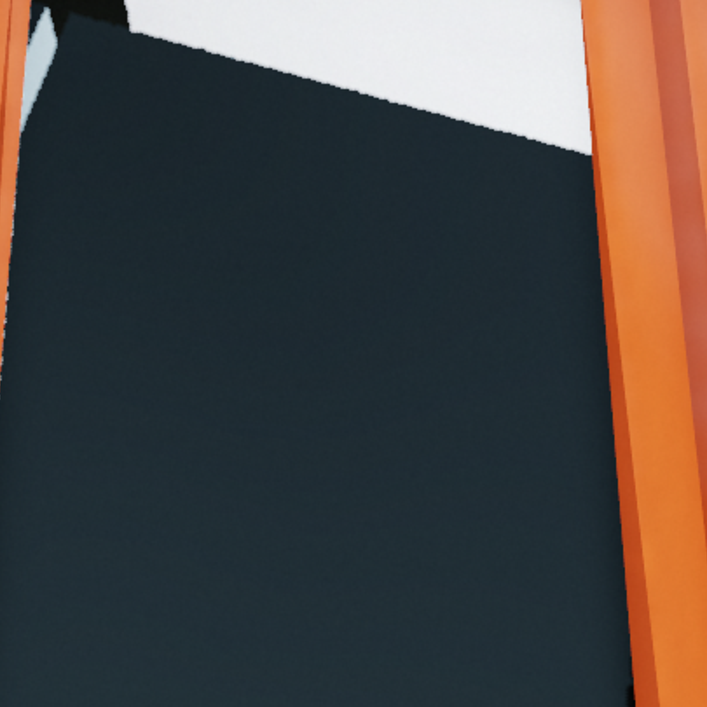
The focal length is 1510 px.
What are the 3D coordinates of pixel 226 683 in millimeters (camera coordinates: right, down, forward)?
(-9, 23, 105)

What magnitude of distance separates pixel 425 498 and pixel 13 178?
41 mm

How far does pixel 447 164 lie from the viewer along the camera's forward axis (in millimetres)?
121

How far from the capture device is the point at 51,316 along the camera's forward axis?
0.115m

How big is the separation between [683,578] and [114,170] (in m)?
0.054

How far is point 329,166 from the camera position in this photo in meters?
0.121

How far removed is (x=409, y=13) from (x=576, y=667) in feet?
0.181

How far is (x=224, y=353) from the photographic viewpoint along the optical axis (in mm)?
114

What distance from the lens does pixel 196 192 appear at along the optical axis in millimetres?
119

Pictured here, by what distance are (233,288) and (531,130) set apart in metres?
0.028

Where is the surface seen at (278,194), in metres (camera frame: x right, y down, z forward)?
(-0.006, -0.013, 0.120)

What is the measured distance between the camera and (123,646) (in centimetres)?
10.6

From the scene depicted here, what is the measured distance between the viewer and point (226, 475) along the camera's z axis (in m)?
0.111

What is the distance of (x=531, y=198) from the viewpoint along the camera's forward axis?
120 mm

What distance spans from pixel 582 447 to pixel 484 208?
0.021m

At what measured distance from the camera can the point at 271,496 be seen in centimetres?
11.0

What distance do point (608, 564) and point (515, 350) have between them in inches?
0.69

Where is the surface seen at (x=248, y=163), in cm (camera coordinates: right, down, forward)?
(-0.8, -1.5, 12.0)
